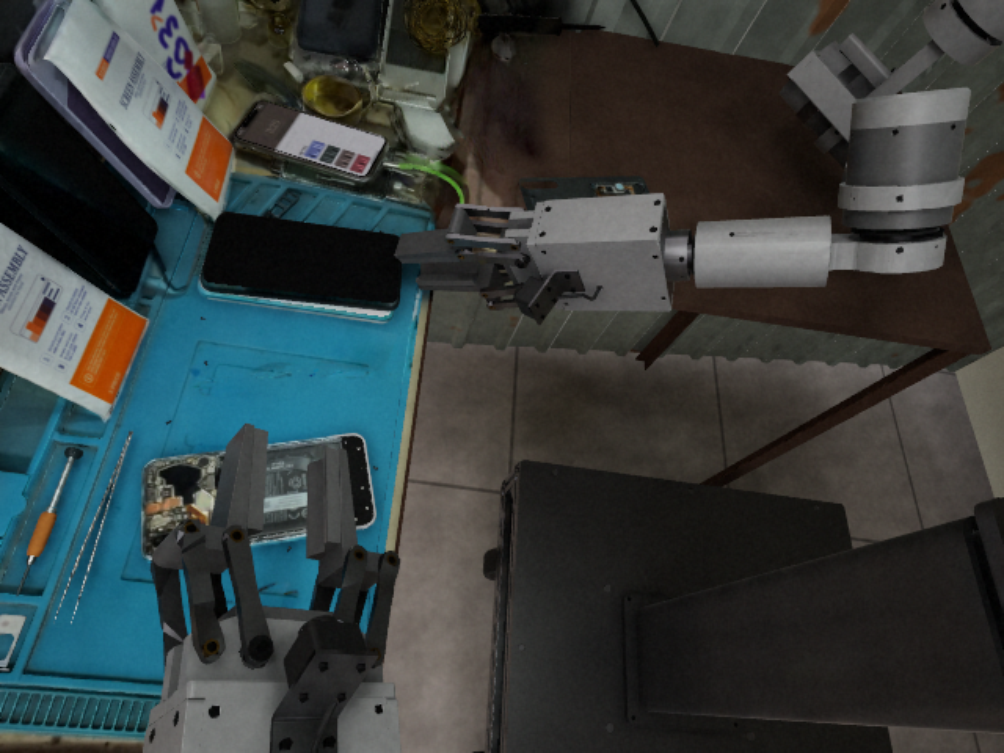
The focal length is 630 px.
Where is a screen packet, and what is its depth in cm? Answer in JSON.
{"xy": [146, 87], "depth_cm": 48.7}
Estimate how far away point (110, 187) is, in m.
0.487
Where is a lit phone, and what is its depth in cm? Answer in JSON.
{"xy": [333, 156], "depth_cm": 59.5}
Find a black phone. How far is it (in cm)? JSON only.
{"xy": [300, 272], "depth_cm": 53.4}
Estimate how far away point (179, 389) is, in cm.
48.5
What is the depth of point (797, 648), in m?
0.597
